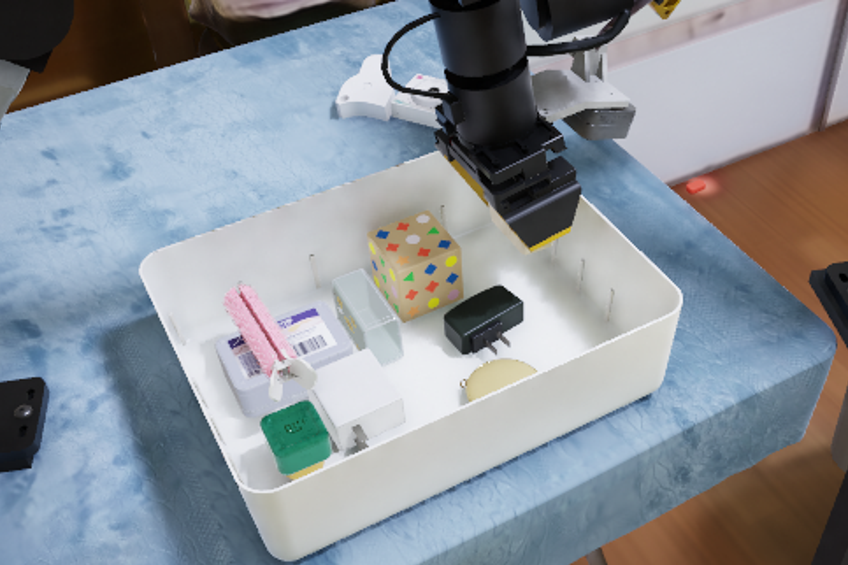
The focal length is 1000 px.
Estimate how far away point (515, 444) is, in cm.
68.0
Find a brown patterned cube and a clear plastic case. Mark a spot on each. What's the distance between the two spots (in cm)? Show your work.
Brown patterned cube: at (432, 265), depth ~ 77.0 cm
Clear plastic case: at (374, 316), depth ~ 73.9 cm
Gap in the image plane ~ 5.7 cm
Depth gap = 77.0 - 73.9 = 3.1 cm
Distance = sqrt(gap in the image plane**2 + depth gap**2) = sqrt(5.7**2 + 3.1**2) = 6.5 cm
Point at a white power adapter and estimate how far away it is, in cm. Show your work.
Position in the image: (357, 411)
Edge pixels: (333, 361), (377, 435)
Span in the image = sqrt((377 - 333)**2 + (435 - 361)**2) = 86 px
Actual span ~ 6.3 cm
Depth = focal length * actual span / span in the image = 1000 * 6.3 / 86 = 73.3 cm
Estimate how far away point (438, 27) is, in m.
0.634
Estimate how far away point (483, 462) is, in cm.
67.5
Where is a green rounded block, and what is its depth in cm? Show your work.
Position in the image: (308, 434)
Edge pixels: (284, 409), (309, 466)
Span in the image = sqrt((309 - 284)**2 + (466 - 409)**2) = 62 px
Actual span ~ 4.3 cm
Depth = focal length * actual span / span in the image = 1000 * 4.3 / 62 = 69.4 cm
